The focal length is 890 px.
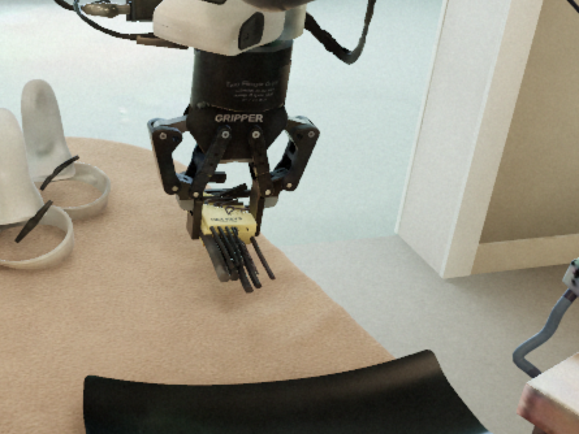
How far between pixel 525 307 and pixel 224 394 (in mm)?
1838

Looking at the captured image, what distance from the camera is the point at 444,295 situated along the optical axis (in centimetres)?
232.1

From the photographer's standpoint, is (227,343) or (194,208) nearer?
(227,343)

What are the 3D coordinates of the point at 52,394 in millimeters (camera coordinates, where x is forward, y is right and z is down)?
(603, -164, 123)

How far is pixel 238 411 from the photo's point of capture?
600 millimetres

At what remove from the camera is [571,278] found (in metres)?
0.687

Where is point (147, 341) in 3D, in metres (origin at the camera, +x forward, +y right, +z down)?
(0.674, -0.109, 0.096)

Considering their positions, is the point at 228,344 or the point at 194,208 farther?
the point at 194,208

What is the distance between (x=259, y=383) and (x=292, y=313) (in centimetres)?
12.6

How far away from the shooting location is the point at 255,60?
2.159 feet

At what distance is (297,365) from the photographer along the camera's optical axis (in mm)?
673

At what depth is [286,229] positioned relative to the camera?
2.541 m

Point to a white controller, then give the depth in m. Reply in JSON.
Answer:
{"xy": [8, 195], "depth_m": 0.714}

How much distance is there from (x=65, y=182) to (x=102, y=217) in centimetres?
8.4

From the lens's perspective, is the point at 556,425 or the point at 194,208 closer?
the point at 556,425

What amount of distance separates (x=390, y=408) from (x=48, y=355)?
0.823ft

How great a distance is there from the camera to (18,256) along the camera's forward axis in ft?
2.489

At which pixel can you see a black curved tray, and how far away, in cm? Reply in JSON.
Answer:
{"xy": [426, 417], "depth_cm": 61.3}

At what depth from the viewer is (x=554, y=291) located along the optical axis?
2413 mm
